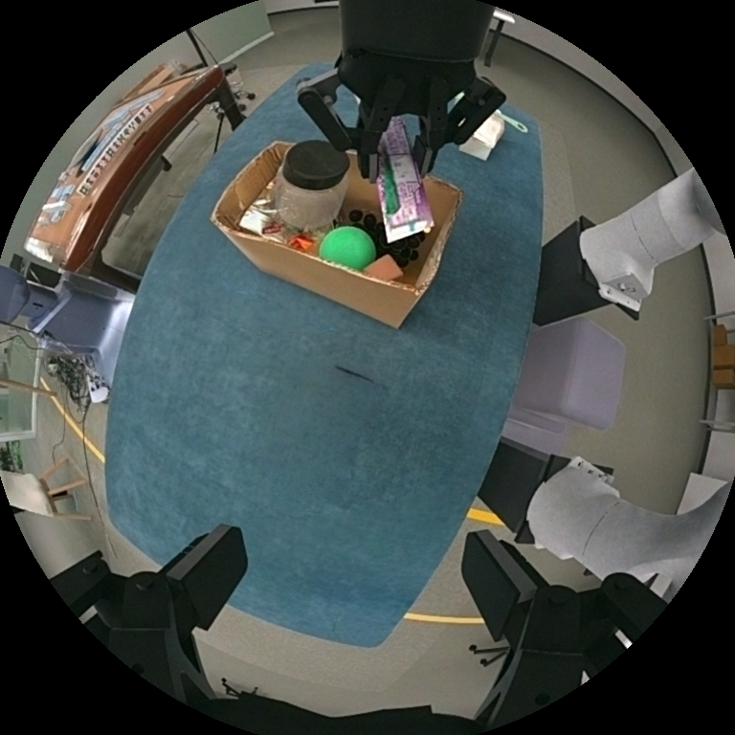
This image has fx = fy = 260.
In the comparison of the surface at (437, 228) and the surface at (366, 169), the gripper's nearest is the surface at (366, 169).
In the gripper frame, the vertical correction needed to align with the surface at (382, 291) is 14.3 centimeters up.
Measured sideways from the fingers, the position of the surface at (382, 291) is 1.9 centimeters right.
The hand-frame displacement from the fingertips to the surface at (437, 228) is 9.4 centimeters right, 25.3 centimeters up and 20.0 centimeters forward.
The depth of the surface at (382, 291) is 23.1 centimeters.
